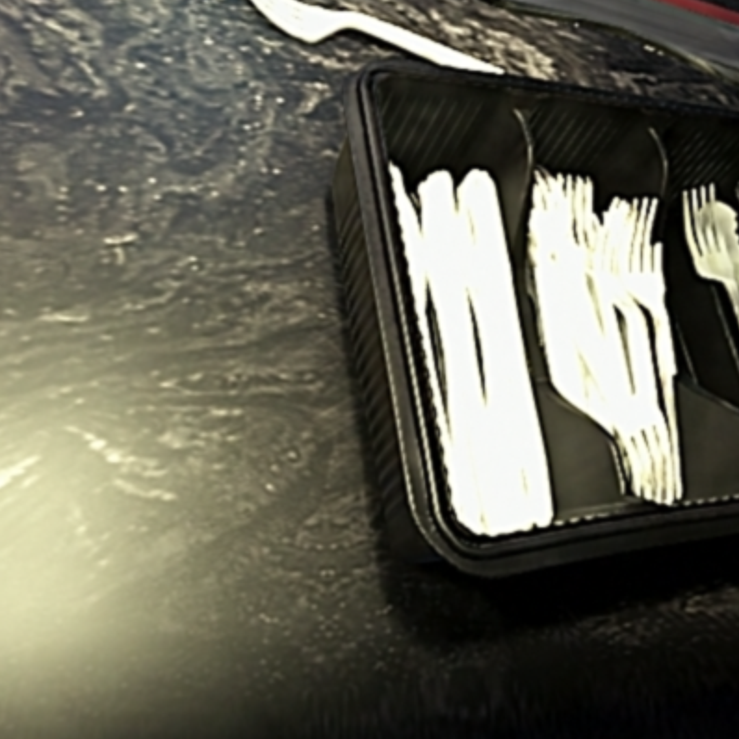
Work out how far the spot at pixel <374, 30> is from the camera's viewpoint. Approximately 0.474 metres.
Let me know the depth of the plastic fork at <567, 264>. Its depth is about 0.416 metres.
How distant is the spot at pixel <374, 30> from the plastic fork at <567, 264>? approx 0.183 metres
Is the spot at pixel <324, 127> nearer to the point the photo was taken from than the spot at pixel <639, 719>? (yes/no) No
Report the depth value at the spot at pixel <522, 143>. It's roughly 0.397 metres from the lens.
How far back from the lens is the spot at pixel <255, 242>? 0.410 metres, roughly.
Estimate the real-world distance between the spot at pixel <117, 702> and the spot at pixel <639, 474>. I get 0.238 metres.
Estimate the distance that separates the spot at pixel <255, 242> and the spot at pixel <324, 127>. roughly 0.085 metres
